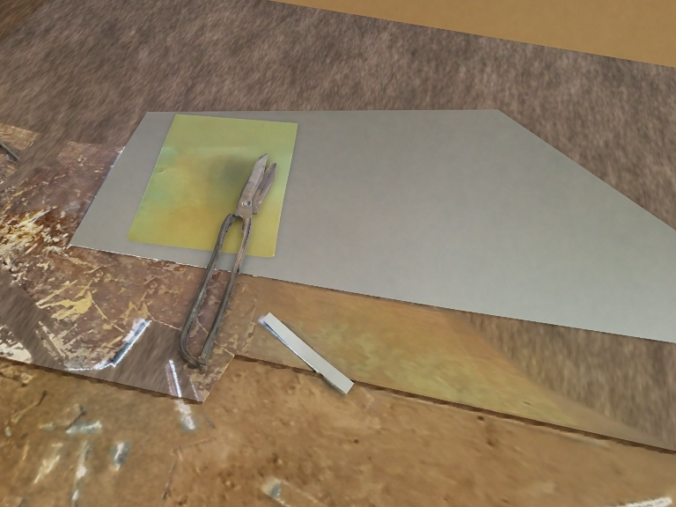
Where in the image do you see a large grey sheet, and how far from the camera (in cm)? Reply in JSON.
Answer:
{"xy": [380, 191], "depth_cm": 135.7}

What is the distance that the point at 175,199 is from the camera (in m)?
1.307

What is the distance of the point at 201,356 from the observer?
106.0cm

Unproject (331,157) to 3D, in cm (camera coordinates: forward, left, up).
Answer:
(141.8, 1.4, 20.3)

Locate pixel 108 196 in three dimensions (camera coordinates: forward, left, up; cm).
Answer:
(130.2, 44.4, 11.0)

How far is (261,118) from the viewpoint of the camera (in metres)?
1.490

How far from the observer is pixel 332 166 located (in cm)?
139.8

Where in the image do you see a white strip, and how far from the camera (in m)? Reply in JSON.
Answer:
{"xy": [285, 334], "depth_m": 1.114}

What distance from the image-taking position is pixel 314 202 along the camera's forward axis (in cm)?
132.6

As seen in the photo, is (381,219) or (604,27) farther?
(604,27)

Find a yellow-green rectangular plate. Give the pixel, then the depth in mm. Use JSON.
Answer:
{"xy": [211, 181], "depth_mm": 1346}

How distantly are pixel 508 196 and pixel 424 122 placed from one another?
0.276 m

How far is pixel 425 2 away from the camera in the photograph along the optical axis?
1902 mm

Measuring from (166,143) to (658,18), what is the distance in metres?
1.441

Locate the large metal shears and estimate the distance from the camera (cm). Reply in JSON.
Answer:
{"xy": [260, 186], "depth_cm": 133.3}

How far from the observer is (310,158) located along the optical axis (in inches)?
55.53

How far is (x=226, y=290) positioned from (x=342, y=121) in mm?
537

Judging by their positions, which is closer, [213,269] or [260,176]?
[213,269]

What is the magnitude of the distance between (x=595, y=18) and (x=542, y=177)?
2.474ft

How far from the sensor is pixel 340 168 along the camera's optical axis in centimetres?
139.6

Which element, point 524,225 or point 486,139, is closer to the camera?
point 524,225
